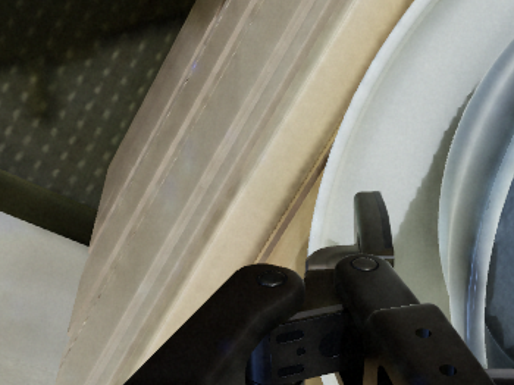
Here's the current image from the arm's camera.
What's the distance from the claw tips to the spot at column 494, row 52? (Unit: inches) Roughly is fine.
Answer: 2
